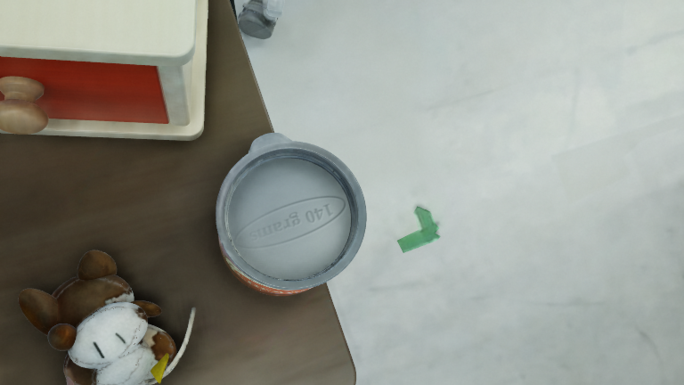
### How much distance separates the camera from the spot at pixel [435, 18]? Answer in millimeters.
The spot at pixel [435, 18] sits about 1190 mm away.

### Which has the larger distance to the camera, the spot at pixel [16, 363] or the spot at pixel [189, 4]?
Probably the spot at pixel [16, 363].

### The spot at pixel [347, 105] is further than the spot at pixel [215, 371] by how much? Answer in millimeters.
Around 804 mm deeper.

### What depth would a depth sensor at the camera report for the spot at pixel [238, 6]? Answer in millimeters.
Its depth is about 1121 mm.

